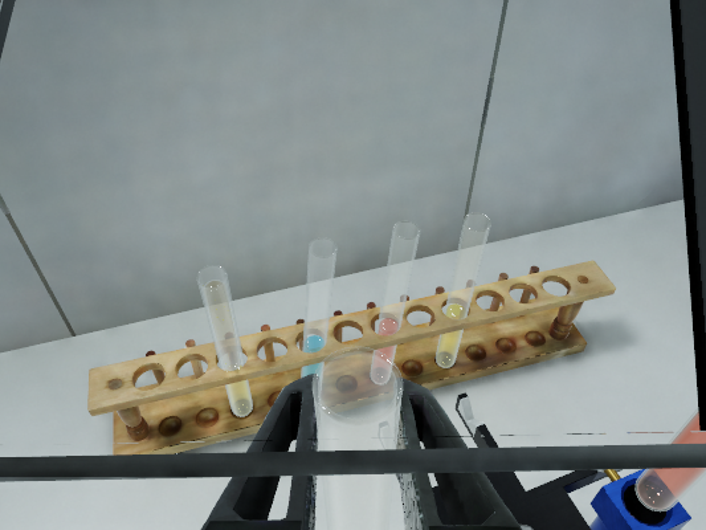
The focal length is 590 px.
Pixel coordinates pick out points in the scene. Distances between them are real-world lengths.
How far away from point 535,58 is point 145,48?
0.314 meters

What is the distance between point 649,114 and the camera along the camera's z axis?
584 mm

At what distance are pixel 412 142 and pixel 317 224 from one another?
116mm

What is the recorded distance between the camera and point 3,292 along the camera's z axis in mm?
494

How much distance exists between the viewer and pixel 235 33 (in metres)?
0.405

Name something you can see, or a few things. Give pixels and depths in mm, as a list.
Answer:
- test tube (212, 282): 352 mm

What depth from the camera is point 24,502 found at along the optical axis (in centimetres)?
43.6

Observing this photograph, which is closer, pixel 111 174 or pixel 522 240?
pixel 111 174

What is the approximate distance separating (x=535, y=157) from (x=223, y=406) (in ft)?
1.230

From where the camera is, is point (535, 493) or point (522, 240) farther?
point (522, 240)

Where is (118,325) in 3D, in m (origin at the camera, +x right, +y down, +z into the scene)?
(-0.224, 0.058, 0.562)

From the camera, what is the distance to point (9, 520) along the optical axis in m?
0.428

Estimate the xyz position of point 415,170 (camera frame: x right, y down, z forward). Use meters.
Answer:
(0.058, -0.088, 0.543)

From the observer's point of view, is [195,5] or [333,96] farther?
[333,96]

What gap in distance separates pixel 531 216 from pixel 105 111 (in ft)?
1.431

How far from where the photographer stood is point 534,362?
0.523 meters

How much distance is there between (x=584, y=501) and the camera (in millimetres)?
439

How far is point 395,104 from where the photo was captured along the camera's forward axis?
486 millimetres
